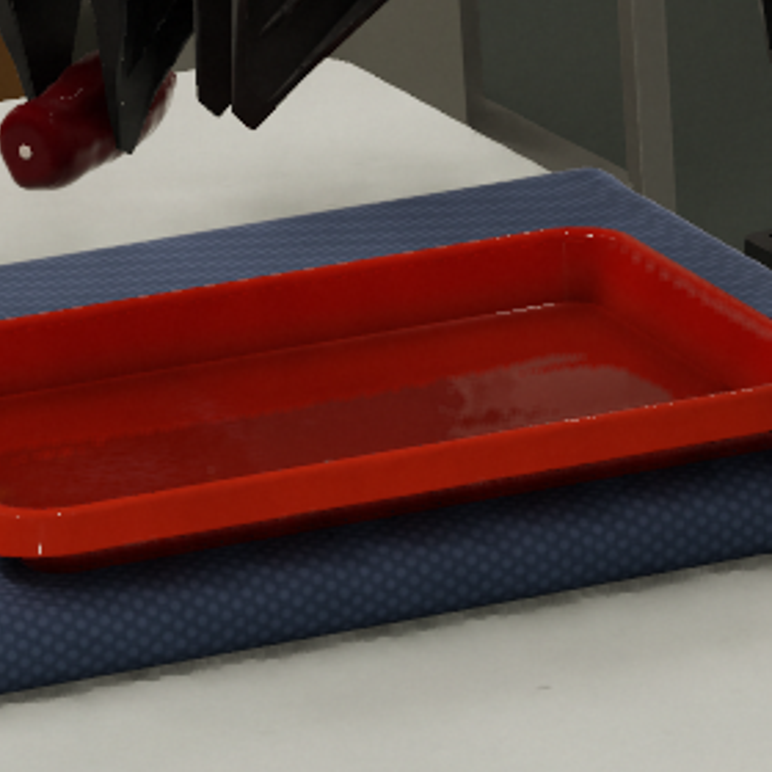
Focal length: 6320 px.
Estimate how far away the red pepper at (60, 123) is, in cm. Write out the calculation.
True size ≈ 3.9 cm
Endpoints: (43, 94), (88, 173)
Apparent size = √((88 − 43)² + (173 − 94)²) = 91 px
Depth = focal length × true size ÷ apparent size = 6320 × 3.9 ÷ 91 = 270.9 cm
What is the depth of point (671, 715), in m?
2.169
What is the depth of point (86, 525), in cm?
223.5
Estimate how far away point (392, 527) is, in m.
2.282
